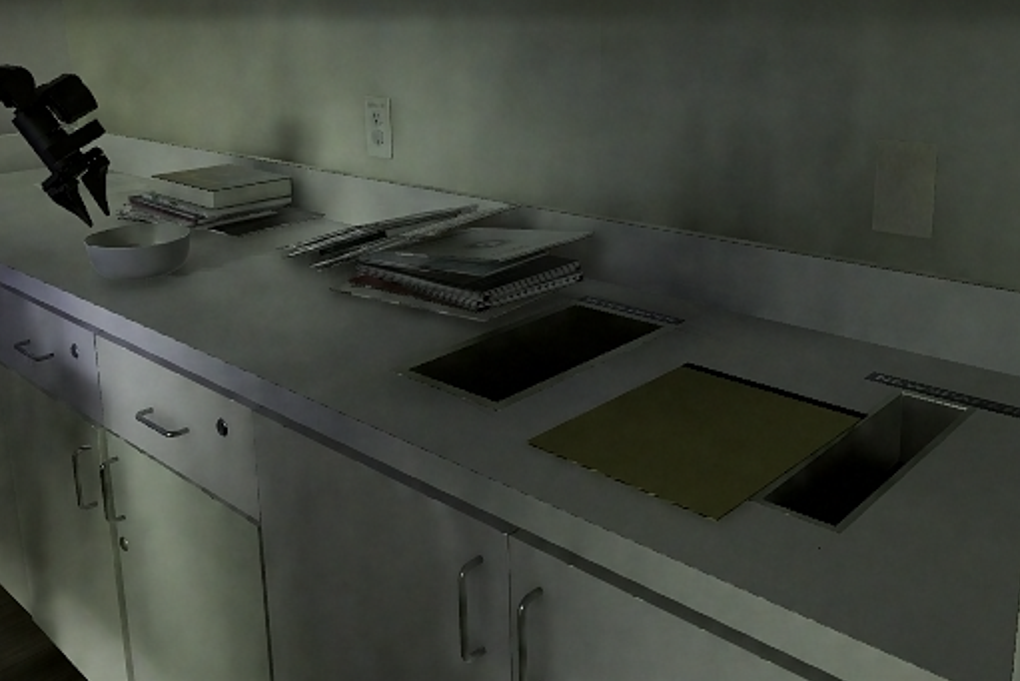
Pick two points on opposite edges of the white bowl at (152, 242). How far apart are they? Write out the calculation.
Real size ≈ 15.9 cm
Opposite edges: (87, 251), (189, 251)
Size in the image = 189 - 87 = 102 px
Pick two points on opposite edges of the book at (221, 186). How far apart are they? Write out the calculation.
Real size ≈ 27.3 cm
Opposite edges: (161, 195), (291, 176)
Size in the image = √((291 - 161)² + (195 - 176)²) = 131 px
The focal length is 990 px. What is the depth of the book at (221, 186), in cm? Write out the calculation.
Depth = focal length × real size / size in the image = 990 × 27.3 / 131 = 206.3 cm
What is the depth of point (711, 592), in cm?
78.9
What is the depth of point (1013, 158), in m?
1.134
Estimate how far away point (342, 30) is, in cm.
194.0
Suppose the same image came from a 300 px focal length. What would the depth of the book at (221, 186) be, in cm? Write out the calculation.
Depth = focal length × real size / size in the image = 300 × 27.3 / 131 = 62.5 cm
